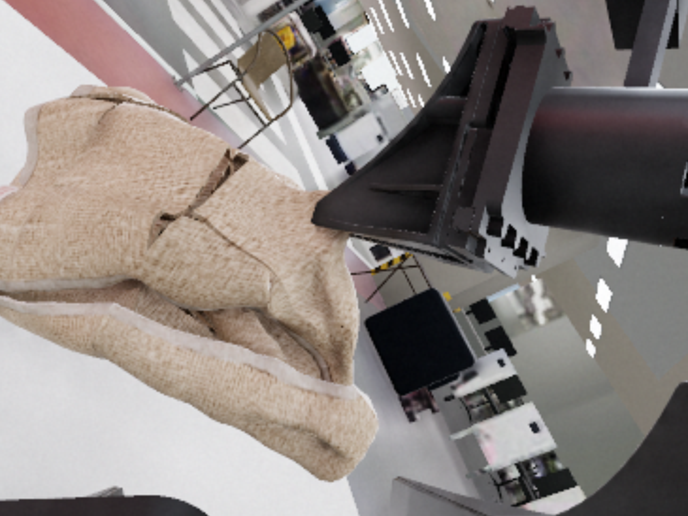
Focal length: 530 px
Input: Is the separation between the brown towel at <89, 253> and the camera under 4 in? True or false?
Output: False.
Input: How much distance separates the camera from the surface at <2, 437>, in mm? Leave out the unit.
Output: 307
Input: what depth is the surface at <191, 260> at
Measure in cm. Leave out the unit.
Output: 24.4
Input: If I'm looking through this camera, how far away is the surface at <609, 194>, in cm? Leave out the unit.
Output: 19.5
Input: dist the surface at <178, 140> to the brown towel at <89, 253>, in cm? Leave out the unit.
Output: 7.6
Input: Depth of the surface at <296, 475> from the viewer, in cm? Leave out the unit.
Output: 65.6
